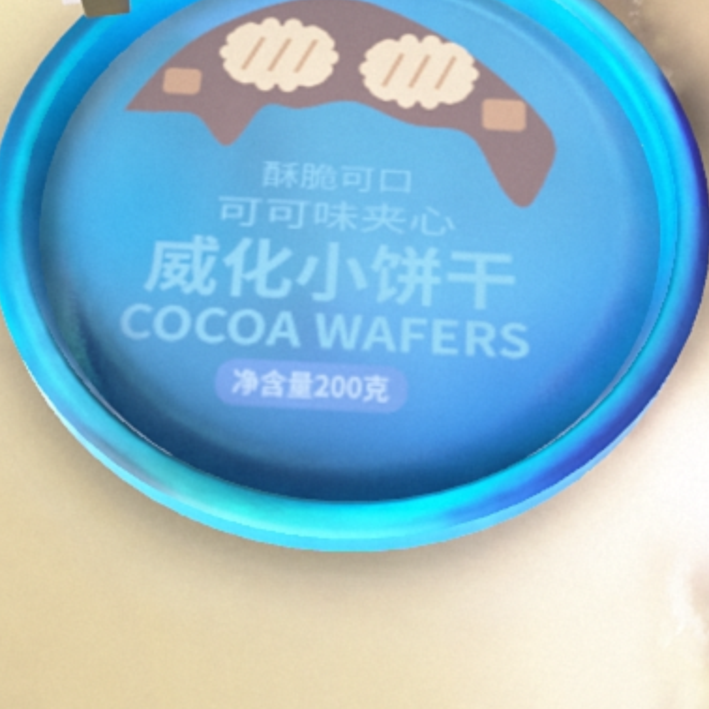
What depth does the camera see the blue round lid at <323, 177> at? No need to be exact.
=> 0.23 m
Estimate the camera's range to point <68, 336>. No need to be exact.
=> 0.22 m
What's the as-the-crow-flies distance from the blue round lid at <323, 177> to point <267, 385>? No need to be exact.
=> 0.04 m
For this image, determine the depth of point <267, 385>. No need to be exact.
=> 0.21 m
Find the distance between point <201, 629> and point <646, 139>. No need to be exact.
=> 0.11 m
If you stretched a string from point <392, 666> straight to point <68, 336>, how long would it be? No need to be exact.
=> 0.07 m
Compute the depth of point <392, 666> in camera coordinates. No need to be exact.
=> 0.20 m
